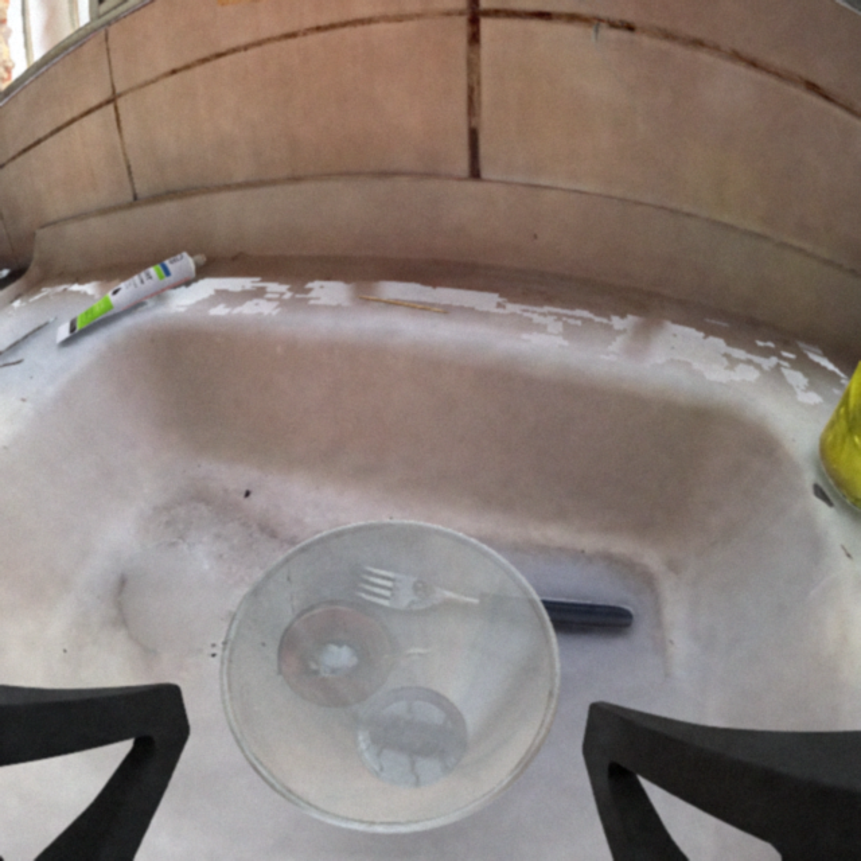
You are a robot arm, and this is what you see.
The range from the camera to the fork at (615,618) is 205 millimetres.
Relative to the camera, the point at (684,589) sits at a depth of 216 millimetres.
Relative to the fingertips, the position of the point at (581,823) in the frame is lower.
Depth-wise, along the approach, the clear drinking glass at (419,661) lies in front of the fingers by 80 millimetres.
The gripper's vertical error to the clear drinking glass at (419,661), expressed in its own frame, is 24 millimetres down.
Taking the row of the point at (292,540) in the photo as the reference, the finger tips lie below it.
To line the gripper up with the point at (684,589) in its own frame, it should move 160 millimetres right and 25 millimetres down.
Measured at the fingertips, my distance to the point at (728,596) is 207 millimetres.
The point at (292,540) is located 193 millimetres from the end effector's fingertips.
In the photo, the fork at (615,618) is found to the right of the gripper.
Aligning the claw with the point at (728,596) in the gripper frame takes 173 millimetres right and 22 millimetres down.
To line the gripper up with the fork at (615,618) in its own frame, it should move 110 millimetres right and 32 millimetres down.
